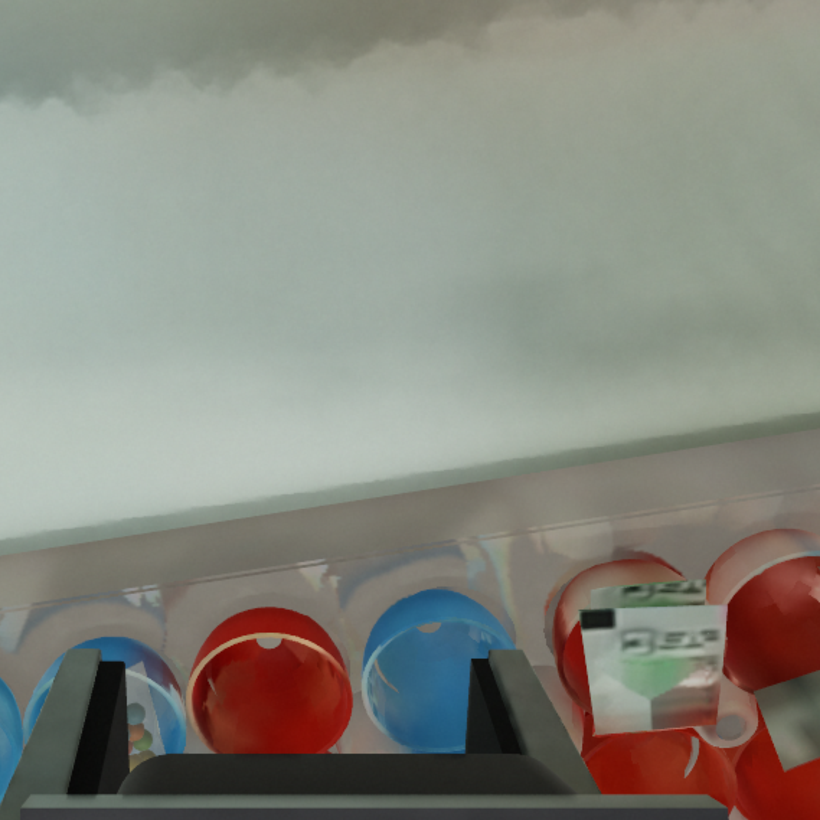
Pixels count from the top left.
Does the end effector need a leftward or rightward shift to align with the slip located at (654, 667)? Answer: Right.
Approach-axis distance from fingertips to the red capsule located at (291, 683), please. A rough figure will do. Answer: Around 3 inches.
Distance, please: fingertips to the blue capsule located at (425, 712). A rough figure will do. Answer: Around 3 inches.
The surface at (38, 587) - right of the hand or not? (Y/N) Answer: N.
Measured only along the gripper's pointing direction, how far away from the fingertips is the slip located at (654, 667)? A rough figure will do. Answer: Around 2 inches.
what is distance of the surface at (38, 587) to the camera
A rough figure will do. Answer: Around 9 inches.
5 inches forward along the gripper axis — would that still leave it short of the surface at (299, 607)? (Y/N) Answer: N.
